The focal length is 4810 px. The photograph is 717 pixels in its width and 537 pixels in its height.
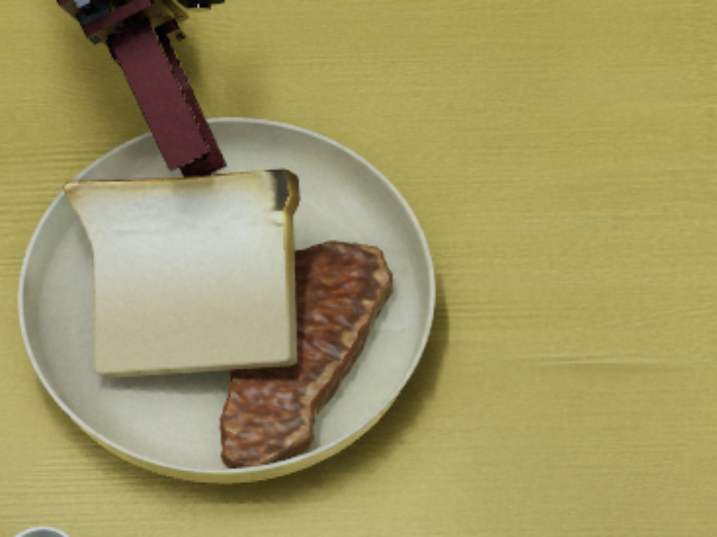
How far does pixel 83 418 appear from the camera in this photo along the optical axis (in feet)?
7.925

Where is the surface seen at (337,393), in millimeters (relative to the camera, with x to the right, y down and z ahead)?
(-11, 63, 2427)

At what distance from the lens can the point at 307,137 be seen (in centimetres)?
247.3

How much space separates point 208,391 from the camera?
2.429 m

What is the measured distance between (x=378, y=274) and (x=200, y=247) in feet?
0.313

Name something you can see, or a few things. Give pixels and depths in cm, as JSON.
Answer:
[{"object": "bread slice", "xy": [192, 293], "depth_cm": 241.2}]

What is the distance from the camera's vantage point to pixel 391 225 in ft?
8.085

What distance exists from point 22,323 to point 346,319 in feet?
0.537

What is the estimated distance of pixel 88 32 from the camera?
7.778ft

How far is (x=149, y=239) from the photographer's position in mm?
2422

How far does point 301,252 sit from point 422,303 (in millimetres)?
70

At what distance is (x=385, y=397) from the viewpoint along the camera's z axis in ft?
7.935

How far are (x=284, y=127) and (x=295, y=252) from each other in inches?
2.66

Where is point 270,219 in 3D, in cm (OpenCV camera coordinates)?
(-4.4, -2.4, 240.4)

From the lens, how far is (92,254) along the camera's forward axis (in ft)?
7.975
